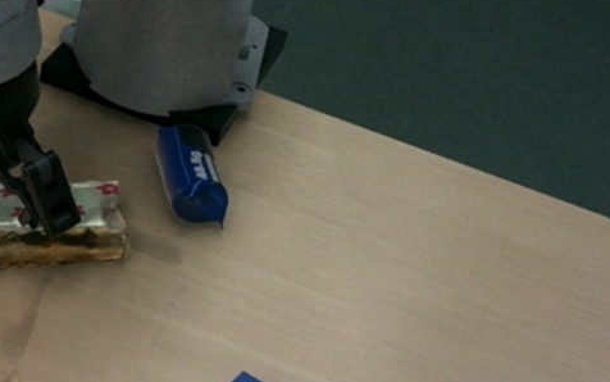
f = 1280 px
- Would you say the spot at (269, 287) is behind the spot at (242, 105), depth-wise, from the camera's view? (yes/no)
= No
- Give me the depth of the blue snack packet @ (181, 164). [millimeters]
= 1031
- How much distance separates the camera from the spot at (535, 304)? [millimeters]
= 1061
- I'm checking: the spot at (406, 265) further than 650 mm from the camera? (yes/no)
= Yes
